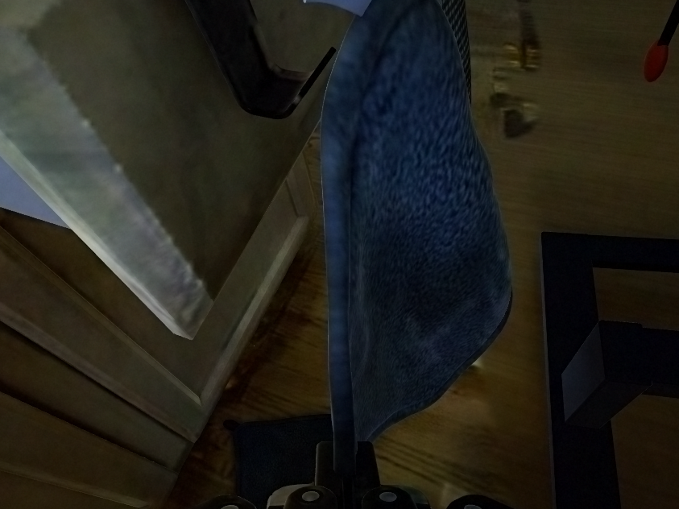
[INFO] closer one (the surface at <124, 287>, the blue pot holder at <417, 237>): blue pot holder at <417, 237>
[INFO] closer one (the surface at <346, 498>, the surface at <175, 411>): surface at <346, 498>
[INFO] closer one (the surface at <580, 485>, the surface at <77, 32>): surface at <77, 32>
